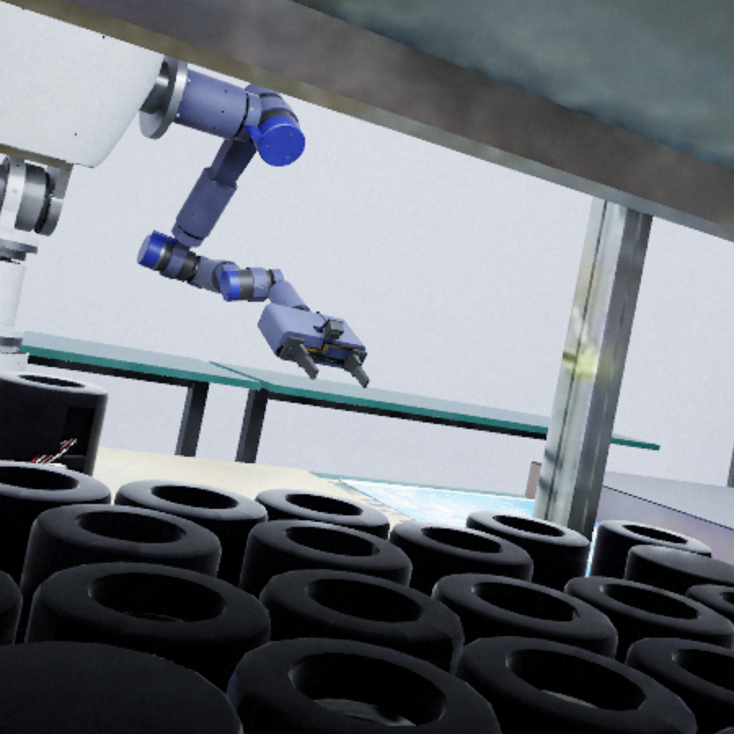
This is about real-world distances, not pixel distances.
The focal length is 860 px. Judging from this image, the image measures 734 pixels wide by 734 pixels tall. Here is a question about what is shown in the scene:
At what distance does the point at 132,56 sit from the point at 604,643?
3.776ft

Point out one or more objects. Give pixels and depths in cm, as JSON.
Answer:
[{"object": "grey metal post", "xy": [574, 437], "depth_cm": 73.1}]

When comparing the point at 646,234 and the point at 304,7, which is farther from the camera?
the point at 646,234

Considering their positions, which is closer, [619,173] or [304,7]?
[304,7]

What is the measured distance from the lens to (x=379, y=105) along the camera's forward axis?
0.552 metres

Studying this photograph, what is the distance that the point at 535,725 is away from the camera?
29.4 cm

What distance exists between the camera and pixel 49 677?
9.62 inches

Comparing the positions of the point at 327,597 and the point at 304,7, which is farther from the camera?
the point at 304,7

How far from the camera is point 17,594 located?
304mm

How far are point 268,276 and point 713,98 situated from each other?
3.176 ft

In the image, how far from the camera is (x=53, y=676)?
246 mm

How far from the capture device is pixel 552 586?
58.6 cm

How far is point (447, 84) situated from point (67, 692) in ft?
1.503

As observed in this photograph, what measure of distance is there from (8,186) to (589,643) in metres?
1.183

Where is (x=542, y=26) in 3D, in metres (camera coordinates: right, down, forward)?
(0.101, -0.196, 0.485)

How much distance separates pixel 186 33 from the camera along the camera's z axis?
487 mm

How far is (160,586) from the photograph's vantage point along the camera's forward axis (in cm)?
35.3

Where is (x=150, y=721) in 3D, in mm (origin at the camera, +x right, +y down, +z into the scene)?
(-57, 93, 232)
